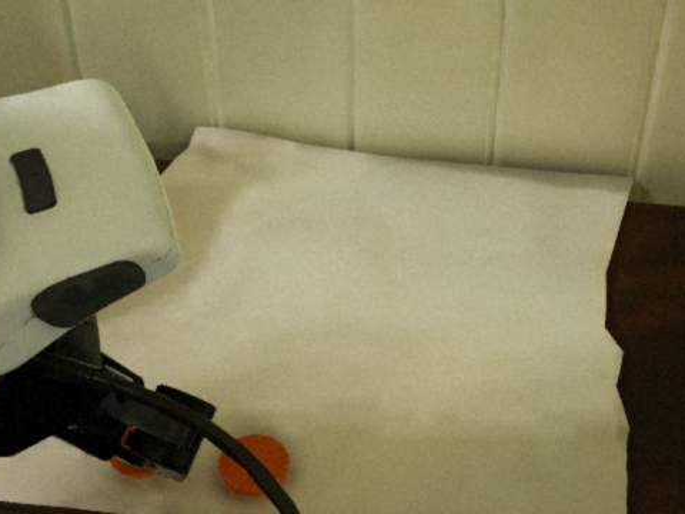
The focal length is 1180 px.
Estimate depth: pixel (438, 389). Measure in inches. Use a full sentence.
The distance from the camera to pixel (438, 389) is 22.5 in.
Distance of pixel (531, 100) from the lens? Measure in inches. Use a full sentence.
The range from the camera to pixel (531, 100) is 26.7 in.
I want to know how far pixel (528, 293) is from the camera. Measure in inches. Use a full sentence.
The picture puts pixel (528, 293) at a depth of 24.5 in.
Work out how far pixel (371, 463) is from the camera's viewpoint. Measure in inches. Use a full sentence.
Pixel (371, 463) sits 21.2 in from the camera.
